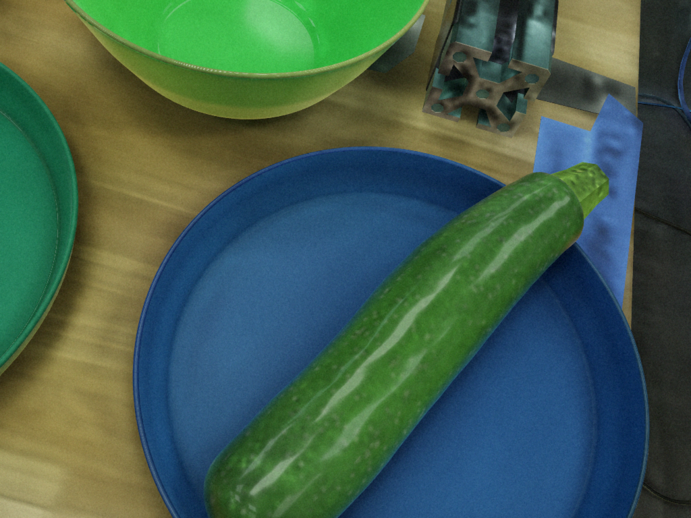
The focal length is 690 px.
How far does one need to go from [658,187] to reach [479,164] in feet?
3.685

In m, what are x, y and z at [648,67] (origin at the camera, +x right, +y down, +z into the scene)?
(0.644, -0.406, 1.461)

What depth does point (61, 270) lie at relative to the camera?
0.238 m

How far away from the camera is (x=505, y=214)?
247 millimetres

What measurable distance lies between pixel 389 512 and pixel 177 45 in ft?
0.737

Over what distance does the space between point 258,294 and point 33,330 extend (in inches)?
3.17

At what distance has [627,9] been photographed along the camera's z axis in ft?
1.291

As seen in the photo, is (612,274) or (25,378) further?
(612,274)

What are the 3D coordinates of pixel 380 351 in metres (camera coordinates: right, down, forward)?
(0.011, 0.029, 0.218)

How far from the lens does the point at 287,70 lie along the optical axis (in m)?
0.324

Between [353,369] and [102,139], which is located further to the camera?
[102,139]

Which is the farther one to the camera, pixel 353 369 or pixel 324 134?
pixel 324 134

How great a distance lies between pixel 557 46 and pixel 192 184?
0.212 m

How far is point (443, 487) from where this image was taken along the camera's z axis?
0.803ft

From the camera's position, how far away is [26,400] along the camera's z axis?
0.777ft

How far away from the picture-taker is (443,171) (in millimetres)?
292

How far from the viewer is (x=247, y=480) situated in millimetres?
199
